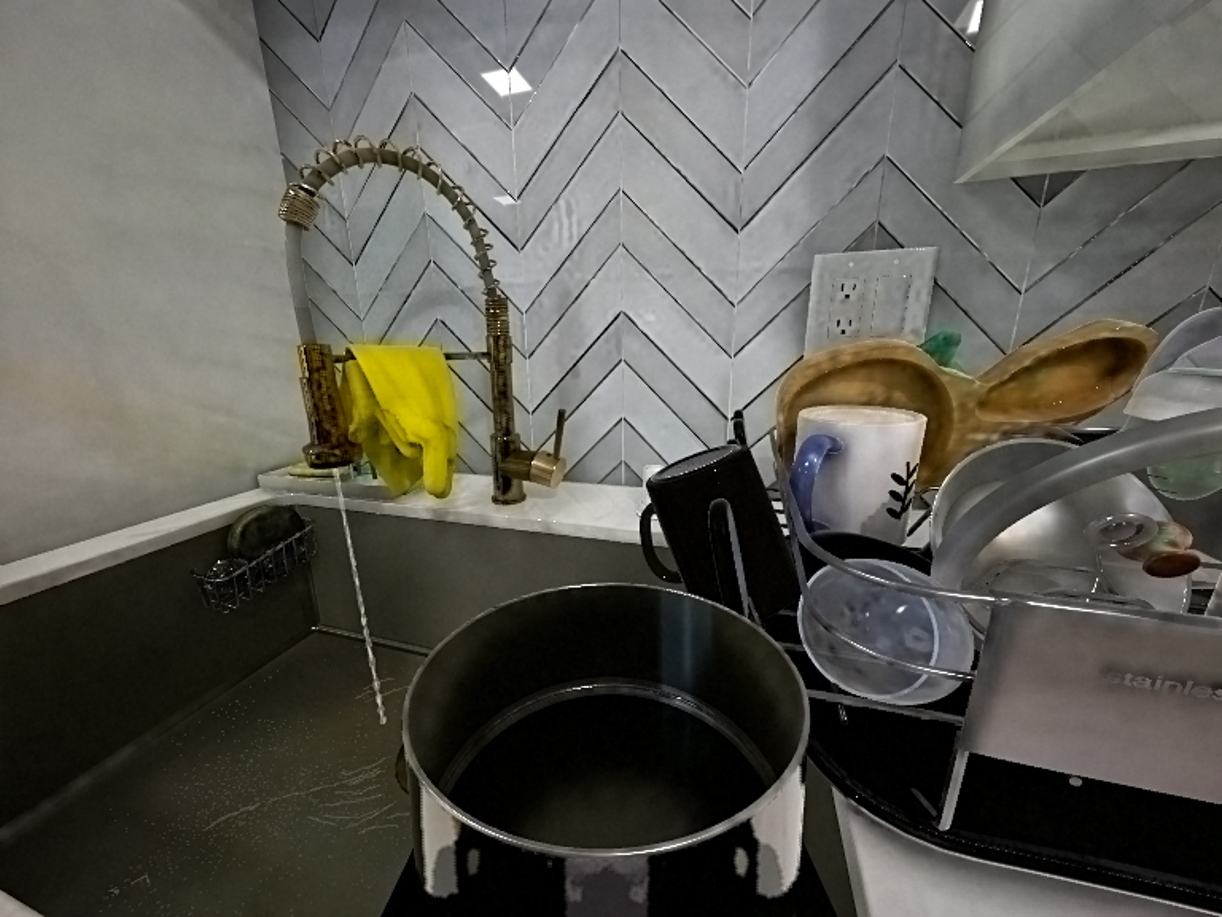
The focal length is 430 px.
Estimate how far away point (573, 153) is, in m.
0.557
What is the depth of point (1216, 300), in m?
0.423
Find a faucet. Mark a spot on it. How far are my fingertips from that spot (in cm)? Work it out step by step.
Where the fingertips would meet: at (609, 818), depth ≈ 9.9 cm
Faucet: at (506, 486), depth ≈ 58.3 cm
Ahead = object depth - fingertip depth = 58.3 - 9.9 = 48.4 cm
Right of the fingertips ≈ -14.1 cm
Down from the fingertips ≈ -4.5 cm
Total distance = sqrt(ahead^2 + right^2 + down^2) = sqrt(48.4^2 + (-14.1)^2 + (-4.5)^2) = 50.6 cm
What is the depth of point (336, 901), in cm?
36.0
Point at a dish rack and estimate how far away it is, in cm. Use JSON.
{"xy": [1035, 651], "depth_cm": 13.9}
